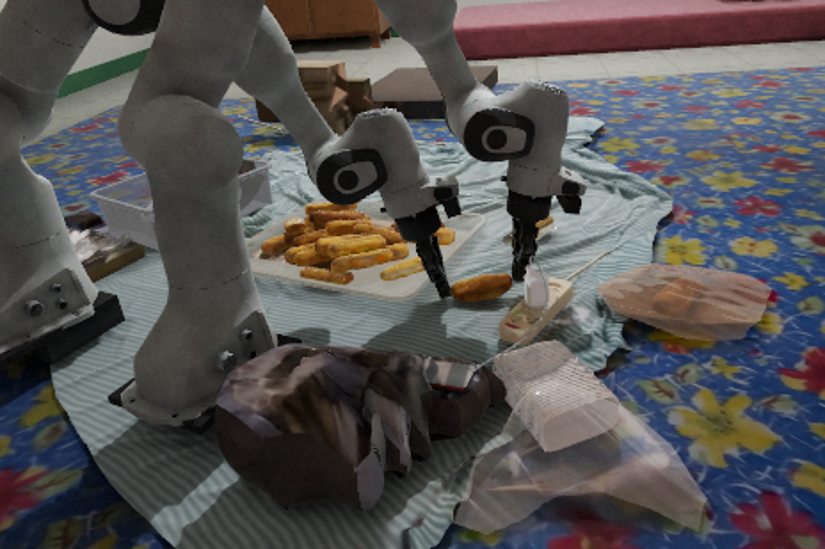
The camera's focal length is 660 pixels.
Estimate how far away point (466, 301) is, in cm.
116.1
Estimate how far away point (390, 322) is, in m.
1.130
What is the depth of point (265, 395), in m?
0.769
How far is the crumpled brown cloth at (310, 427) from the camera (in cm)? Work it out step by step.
Actual size: about 30.1 cm
Edges: (215, 423), (462, 434)
Size in the image = sqrt((462 - 215)^2 + (434 - 423)^2) = 247 px
Depth = focal length * actual size / size in the image = 660 * 30.1 / 247 = 80.4 cm
